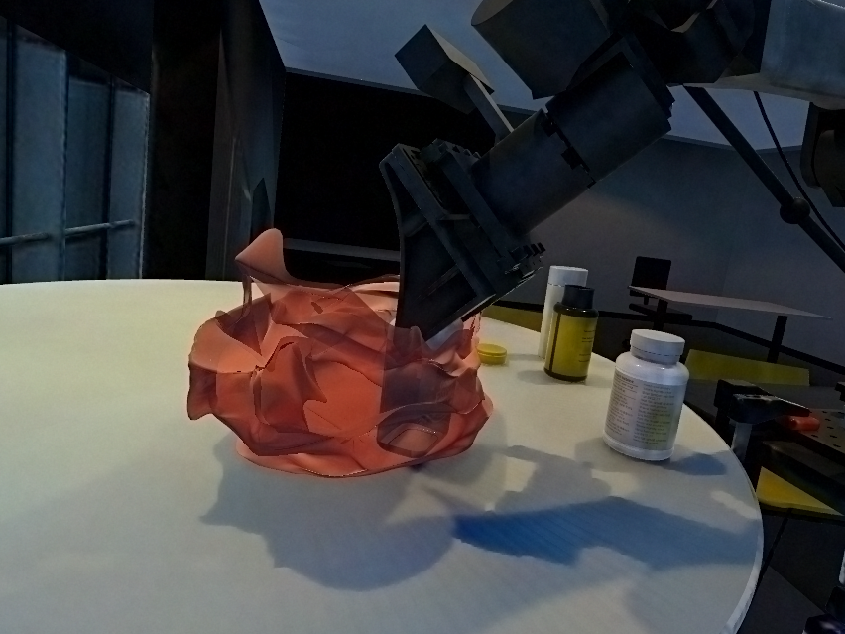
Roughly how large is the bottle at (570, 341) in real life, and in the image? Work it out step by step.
Real span ≈ 11.0 cm
Edge pixels: (564, 380), (580, 285)
Span in pixels = √((580 - 564)² + (380 - 285)²) = 96 px
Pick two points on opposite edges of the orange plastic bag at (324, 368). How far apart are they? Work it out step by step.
Real span ≈ 19.6 cm
Edge pixels: (204, 323), (481, 428)
Span in pixels = √((481 - 204)² + (428 - 323)²) = 296 px
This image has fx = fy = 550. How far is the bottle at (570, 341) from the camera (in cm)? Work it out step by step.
Distance from the camera = focal length · real span / span in pixels = 550 · 11.0 / 96 = 63.0 cm
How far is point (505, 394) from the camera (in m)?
0.55
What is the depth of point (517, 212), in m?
0.33
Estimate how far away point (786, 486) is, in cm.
129.6
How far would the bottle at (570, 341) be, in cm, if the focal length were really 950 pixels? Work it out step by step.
Distance from the camera = focal length · real span / span in pixels = 950 · 11.0 / 96 = 108.9 cm
